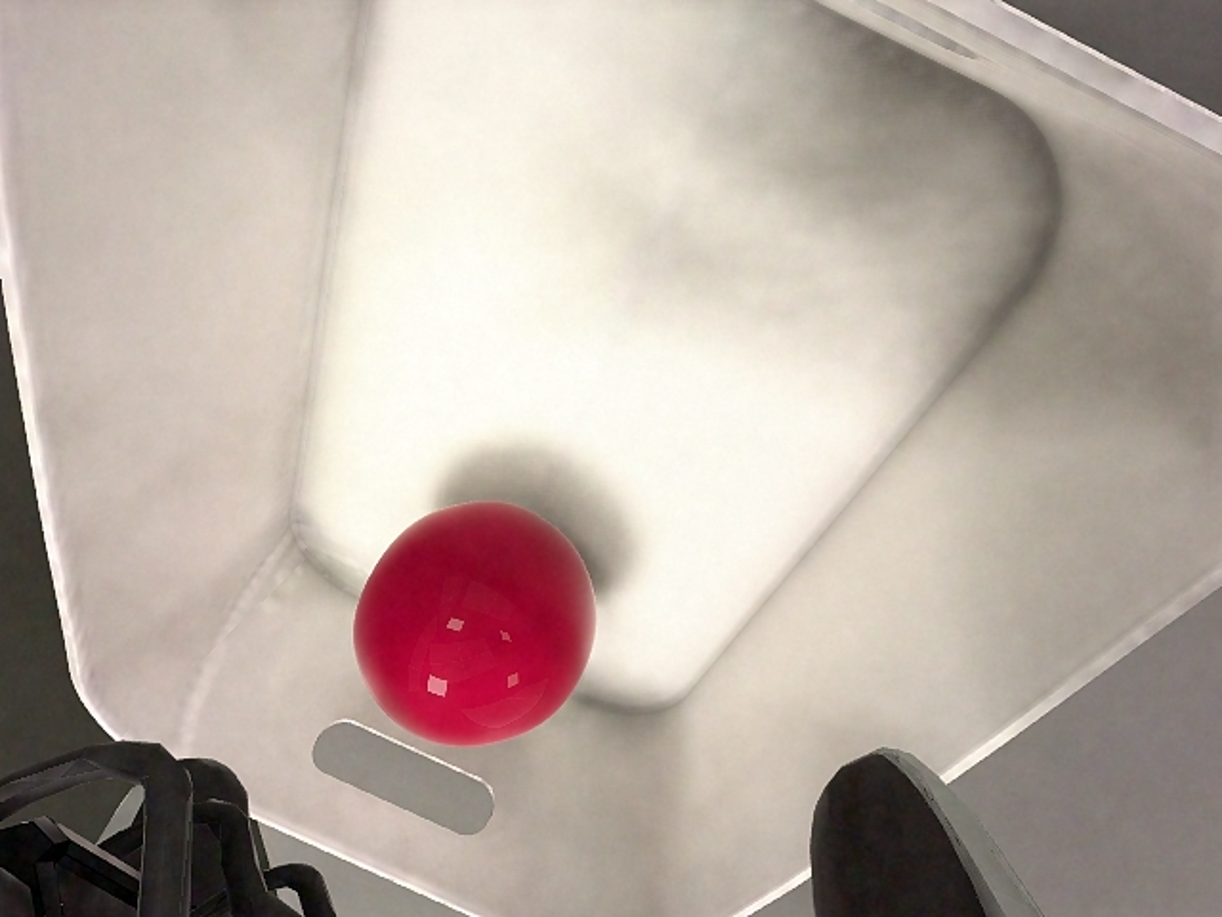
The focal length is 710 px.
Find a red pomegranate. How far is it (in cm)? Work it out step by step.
Position in the image: (436, 614)
Endpoints: (406, 729), (546, 520)
Span in the image = √((546 − 406)² + (729 − 520)²) = 252 px
Physical span ≈ 7.5 cm
Distance from the camera = focal length × physical span / span in the image = 710 × 7.5 / 252 = 21.1 cm
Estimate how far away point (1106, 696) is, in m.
0.245
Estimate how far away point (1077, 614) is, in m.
0.127
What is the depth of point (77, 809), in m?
0.583
